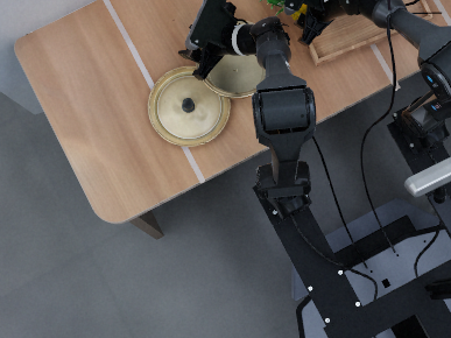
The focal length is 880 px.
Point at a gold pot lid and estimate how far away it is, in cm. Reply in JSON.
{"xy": [177, 96], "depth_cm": 180.5}
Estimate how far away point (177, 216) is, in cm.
251.5
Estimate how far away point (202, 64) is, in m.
1.674
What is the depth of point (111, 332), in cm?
246.2
